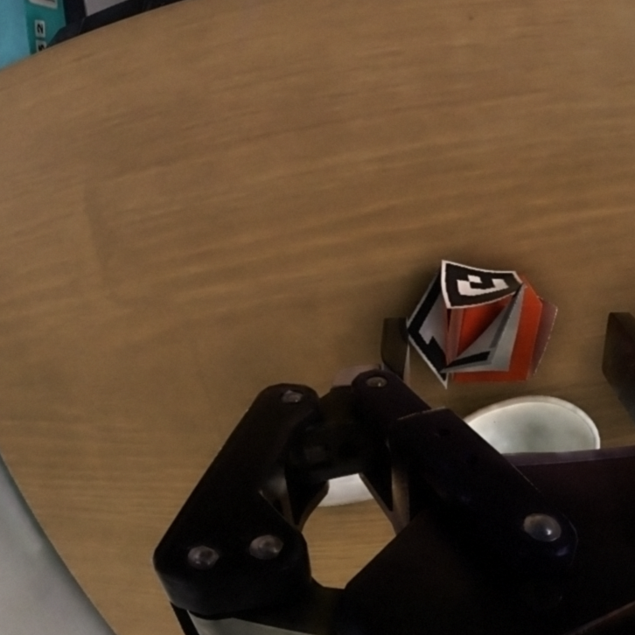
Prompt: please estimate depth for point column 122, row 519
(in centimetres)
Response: The depth is 26.9 cm.

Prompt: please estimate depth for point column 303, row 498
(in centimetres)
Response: The depth is 11.7 cm.

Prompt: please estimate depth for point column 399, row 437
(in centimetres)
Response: The depth is 9.6 cm.

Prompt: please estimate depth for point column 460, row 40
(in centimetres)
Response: The depth is 15.7 cm.

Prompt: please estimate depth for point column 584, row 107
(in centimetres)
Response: The depth is 15.8 cm.

